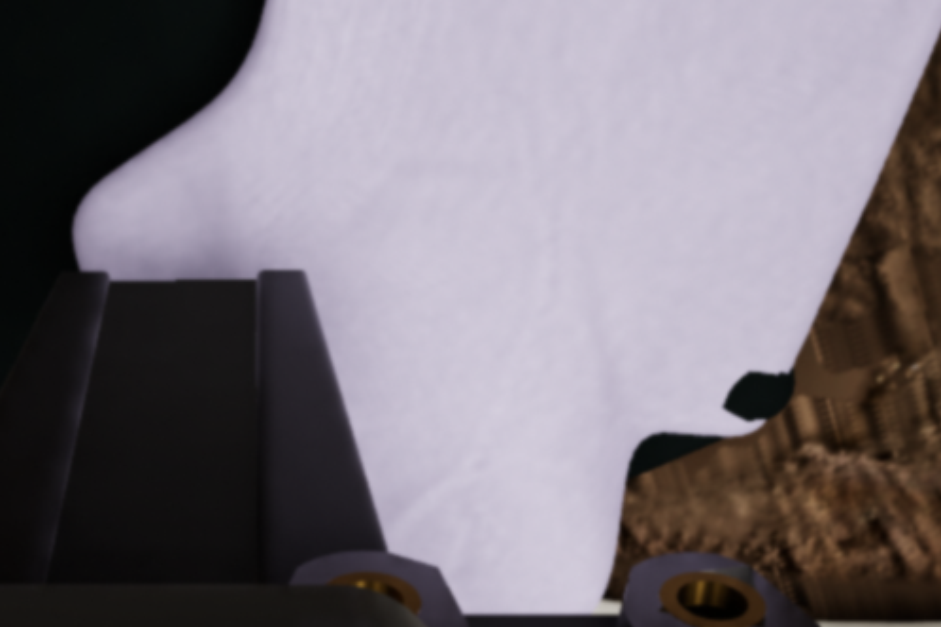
Along the direction of approach, how far does the spot at (509,189) lie ahead of the tips? Reply in plain English.
Looking down the gripper's axis, the fingertips are behind the spot at (509,189) by 15mm.

Report the spot at (509,189)'s offset above or below the gripper's aim line in the gripper's frame. Reply in plain English.
For the arm to point straight at the spot at (509,189), its up/down shift in the gripper's own frame is 15mm up.

For alignment with the spot at (509,189), what lateral step should the arm take? Reply in plain English.
The TCP must translate sideways to align with the spot at (509,189), by 32mm right.

